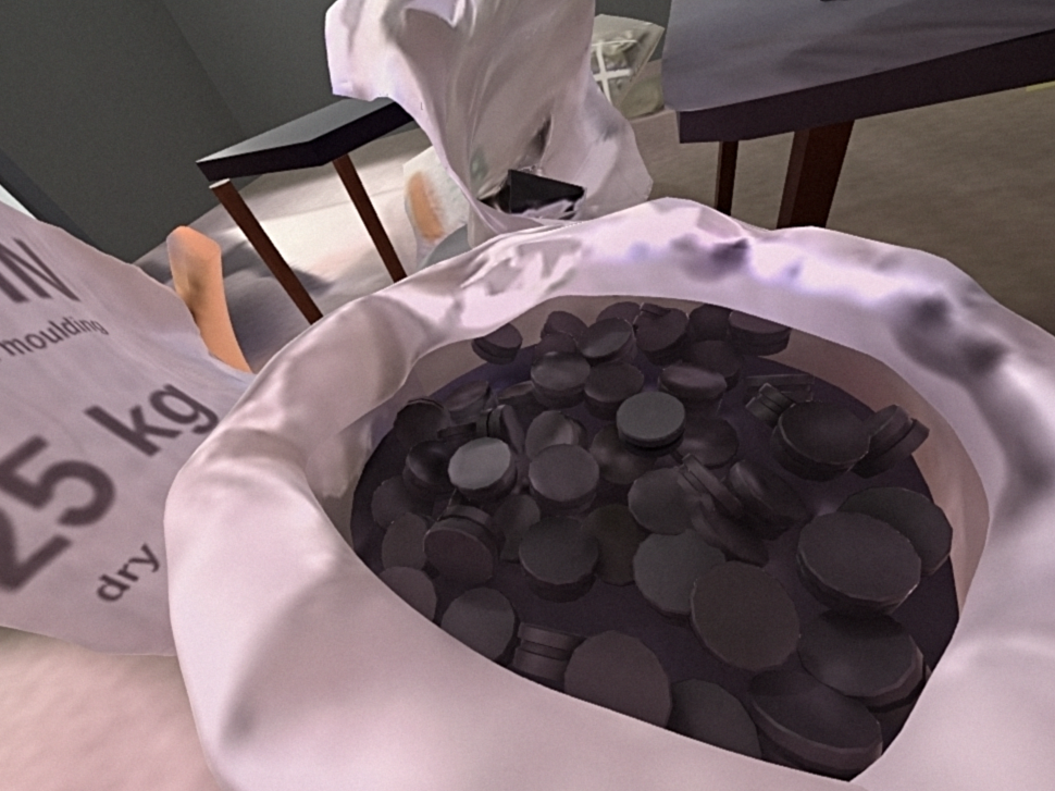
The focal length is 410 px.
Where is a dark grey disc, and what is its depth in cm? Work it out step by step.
Location: (646, 435)
Edges: (616, 424), (685, 424)
Apparent span = 685 − 616 = 69 px
True span ≈ 3.3 cm
Distance = focal length × true span / apparent span = 410 × 3.3 / 69 = 19.6 cm
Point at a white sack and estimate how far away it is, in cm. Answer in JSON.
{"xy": [506, 96], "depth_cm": 51.0}
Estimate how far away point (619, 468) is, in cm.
22.1
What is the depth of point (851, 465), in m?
0.177
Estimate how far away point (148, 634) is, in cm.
29.6
